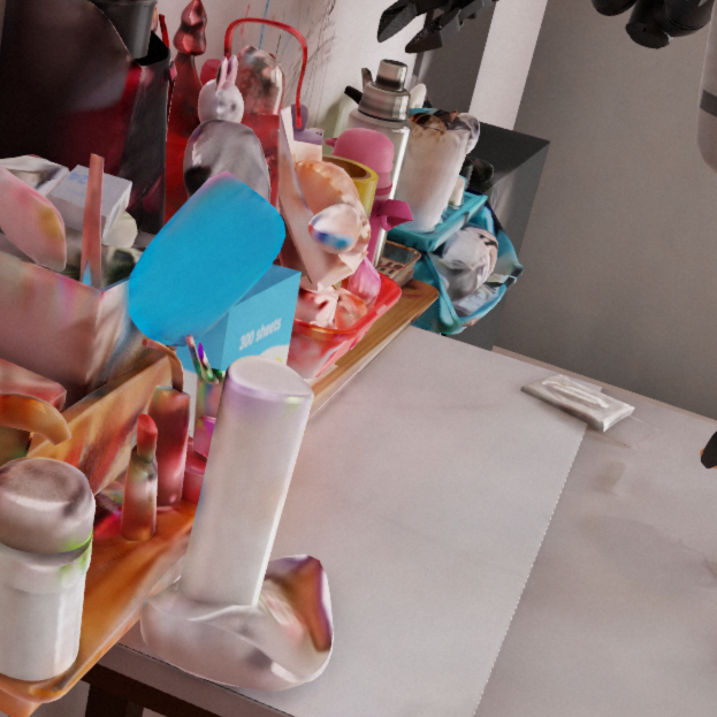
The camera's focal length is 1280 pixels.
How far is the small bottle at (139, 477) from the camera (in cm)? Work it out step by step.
True size ≈ 10.0 cm
Endpoints: (136, 540), (144, 414)
Apparent size = √((144 - 136)² + (540 - 414)²) = 126 px
Distance from the camera = focal length · true size / apparent size = 1280 · 10.0 / 126 = 101.6 cm
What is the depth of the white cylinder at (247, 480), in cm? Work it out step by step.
True size ≈ 18.5 cm
Endpoints: (220, 604), (275, 359)
Apparent size = √((275 - 220)² + (604 - 359)²) = 251 px
Distance from the camera = focal length · true size / apparent size = 1280 · 18.5 / 251 = 94.3 cm
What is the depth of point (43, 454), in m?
0.928
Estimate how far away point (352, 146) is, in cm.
158.6
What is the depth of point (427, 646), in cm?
102.1
